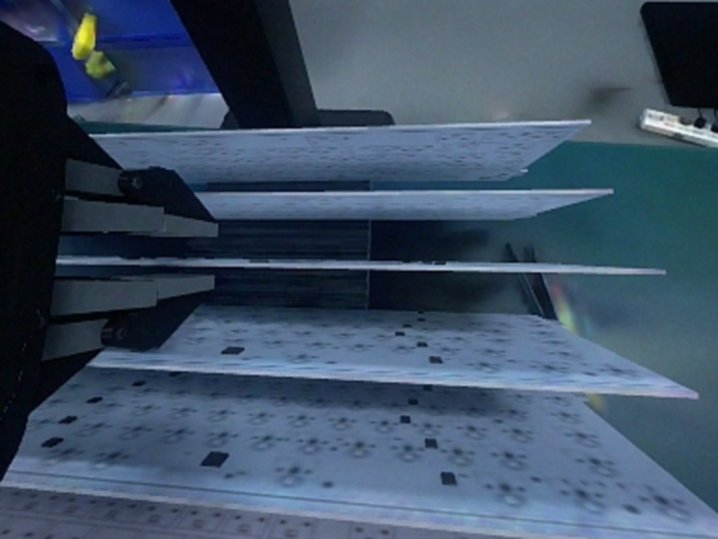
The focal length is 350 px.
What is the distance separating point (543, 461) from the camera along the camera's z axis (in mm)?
146

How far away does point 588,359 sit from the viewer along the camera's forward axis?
0.498ft

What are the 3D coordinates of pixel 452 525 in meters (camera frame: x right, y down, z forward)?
(0.026, 0.068, 0.115)

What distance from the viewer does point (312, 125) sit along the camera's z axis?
34.73 inches

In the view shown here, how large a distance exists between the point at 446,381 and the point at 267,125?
78.4cm

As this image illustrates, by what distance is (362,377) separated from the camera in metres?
0.129

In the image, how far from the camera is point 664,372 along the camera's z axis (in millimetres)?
244

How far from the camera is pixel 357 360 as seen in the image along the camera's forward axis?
14.5cm

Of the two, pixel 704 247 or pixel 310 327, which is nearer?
pixel 310 327

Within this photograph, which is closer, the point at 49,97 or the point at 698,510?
the point at 49,97

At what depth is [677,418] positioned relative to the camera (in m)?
0.236

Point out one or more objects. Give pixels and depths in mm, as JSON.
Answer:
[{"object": "white circuit board", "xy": [407, 338], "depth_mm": 180}]

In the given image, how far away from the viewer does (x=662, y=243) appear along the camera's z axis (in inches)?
10.58

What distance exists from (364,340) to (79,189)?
0.127 meters

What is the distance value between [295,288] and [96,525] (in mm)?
145

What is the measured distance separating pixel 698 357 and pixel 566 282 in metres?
0.085

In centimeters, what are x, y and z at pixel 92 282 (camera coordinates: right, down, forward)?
(-7.0, 0.1, 9.2)

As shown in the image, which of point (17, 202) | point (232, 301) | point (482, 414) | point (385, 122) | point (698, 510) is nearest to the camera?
point (17, 202)
